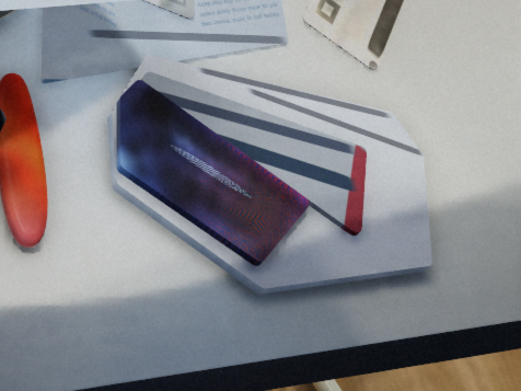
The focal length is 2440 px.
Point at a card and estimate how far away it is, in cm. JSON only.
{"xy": [291, 159], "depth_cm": 105.8}
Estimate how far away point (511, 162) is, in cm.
111.9
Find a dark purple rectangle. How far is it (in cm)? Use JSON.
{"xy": [221, 195], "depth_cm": 103.1}
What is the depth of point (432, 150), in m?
1.104
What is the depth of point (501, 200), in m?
1.104
